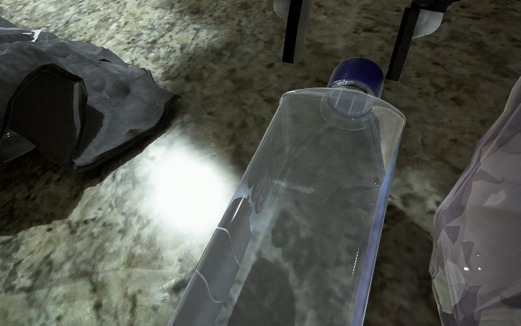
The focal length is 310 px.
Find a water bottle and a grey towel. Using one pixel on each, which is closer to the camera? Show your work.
Water bottle: at (329, 204), depth ≈ 11.3 cm
Grey towel: at (112, 102), depth ≈ 24.0 cm
Depths: 11.3 < 24.0
Closer to the camera: water bottle
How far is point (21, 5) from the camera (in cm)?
40.2
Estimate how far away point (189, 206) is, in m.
0.190
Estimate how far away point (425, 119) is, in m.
0.206
